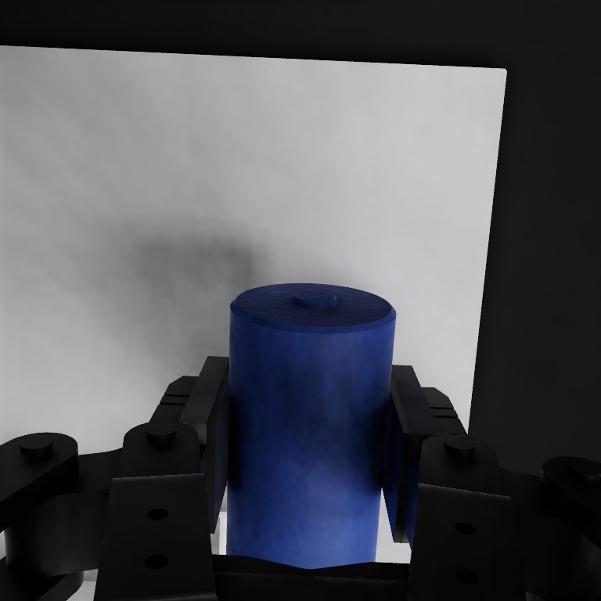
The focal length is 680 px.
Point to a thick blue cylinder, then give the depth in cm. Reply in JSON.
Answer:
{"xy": [310, 482], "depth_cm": 12.8}

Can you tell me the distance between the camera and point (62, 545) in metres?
0.106

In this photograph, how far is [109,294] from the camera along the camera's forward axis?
17.6 centimetres

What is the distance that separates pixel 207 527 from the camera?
0.080 m

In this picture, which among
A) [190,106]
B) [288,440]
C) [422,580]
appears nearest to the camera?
[422,580]

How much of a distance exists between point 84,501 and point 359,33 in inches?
4.88

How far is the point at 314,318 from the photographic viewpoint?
4.92 inches

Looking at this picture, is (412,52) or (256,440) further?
(412,52)

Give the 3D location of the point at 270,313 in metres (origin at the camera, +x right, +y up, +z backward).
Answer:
(-0.006, -0.002, -0.127)

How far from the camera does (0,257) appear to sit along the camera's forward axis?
174mm

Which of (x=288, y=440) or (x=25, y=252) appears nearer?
(x=288, y=440)

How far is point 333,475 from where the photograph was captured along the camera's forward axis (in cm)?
12.8

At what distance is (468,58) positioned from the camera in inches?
6.62

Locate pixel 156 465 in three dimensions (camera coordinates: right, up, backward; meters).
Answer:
(-0.022, -0.025, -0.103)

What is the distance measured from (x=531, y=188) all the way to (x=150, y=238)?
0.098m

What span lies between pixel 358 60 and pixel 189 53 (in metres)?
0.042

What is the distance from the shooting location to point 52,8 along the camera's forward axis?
16.6 cm

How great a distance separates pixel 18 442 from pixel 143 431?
19mm
